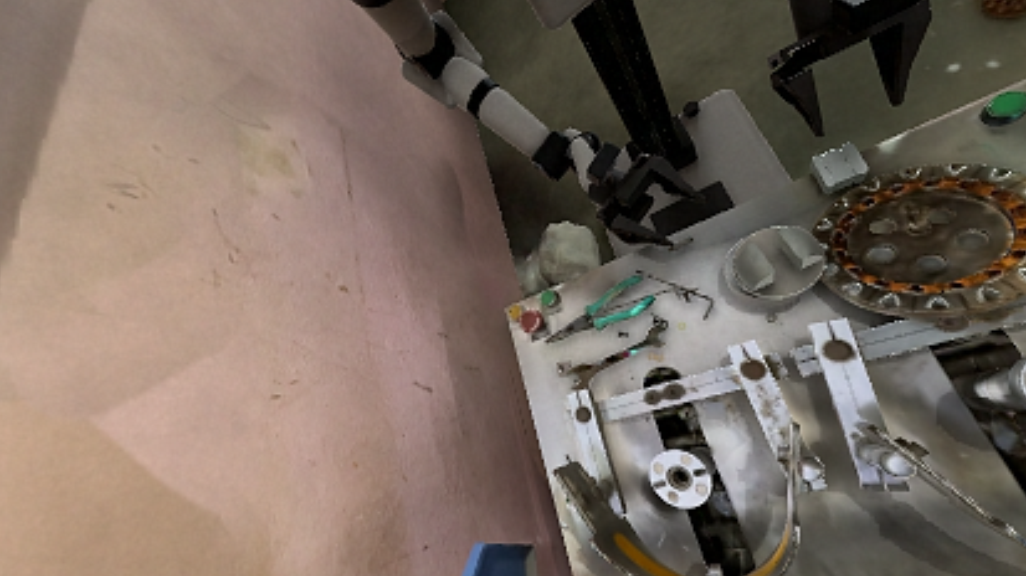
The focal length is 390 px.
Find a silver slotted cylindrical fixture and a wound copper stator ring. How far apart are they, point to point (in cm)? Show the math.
Silver slotted cylindrical fixture: pixel (778, 264), depth ≈ 42.4 cm
Wound copper stator ring: pixel (898, 229), depth ≈ 40.0 cm
Offset across the image ≈ 10.9 cm
Depth offset = 42.4 - 40.0 = 2.4 cm
Distance = sqrt(offset across the image^2 + depth offset^2) = sqrt(10.9^2 + 2.4^2) = 11.2 cm
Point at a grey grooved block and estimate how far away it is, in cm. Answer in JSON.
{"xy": [823, 167], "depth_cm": 44.5}
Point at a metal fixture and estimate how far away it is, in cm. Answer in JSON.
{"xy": [753, 376], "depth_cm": 41.7}
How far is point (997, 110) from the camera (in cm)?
37.8
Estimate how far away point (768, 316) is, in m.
0.461
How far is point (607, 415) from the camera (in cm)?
51.7
